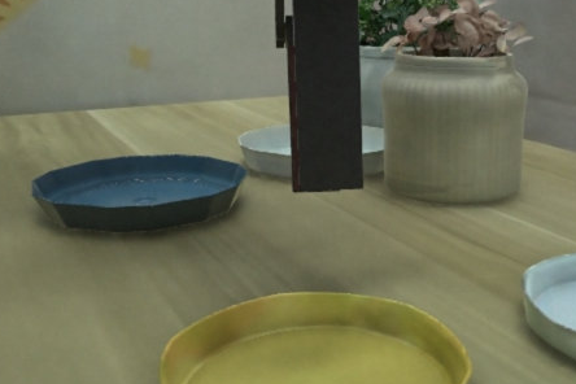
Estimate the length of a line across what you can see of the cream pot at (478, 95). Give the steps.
True size ≈ 10.0 cm
Opposite edges: (381, 94), (526, 105)
Apparent size = √((526 - 381)² + (105 - 94)²) = 145 px
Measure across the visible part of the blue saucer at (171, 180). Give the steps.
True size ≈ 12.4 cm
Opposite edges: (33, 199), (242, 187)
Apparent size = √((242 - 33)² + (199 - 187)²) = 209 px
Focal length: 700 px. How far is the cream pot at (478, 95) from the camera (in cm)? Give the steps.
Distance from the camera = focal length × true size / apparent size = 700 × 10.0 / 145 = 48.3 cm
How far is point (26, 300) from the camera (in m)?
0.331
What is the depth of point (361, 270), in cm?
37.0
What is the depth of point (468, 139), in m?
0.466
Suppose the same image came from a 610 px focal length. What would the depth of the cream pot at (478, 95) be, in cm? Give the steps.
Distance from the camera = focal length × true size / apparent size = 610 × 10.0 / 145 = 42.1 cm
